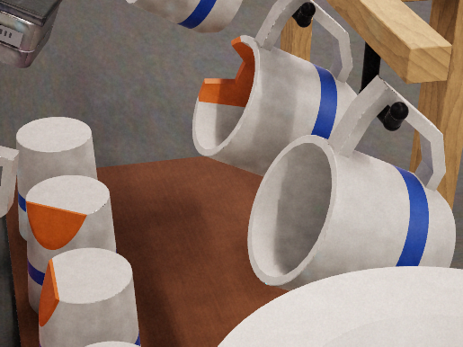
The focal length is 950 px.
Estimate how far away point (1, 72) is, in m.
0.813
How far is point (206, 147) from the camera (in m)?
0.420
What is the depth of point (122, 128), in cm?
73.8
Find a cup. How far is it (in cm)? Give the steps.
Pixel: (401, 225)
Opposite edges: (256, 194), (444, 166)
Apparent span = sqrt((444 - 256)^2 + (194 - 166)^2) = 190 px
Real span: about 7.2 cm
Depth = focal length * real span / apparent span = 950 * 7.2 / 190 = 36.0 cm
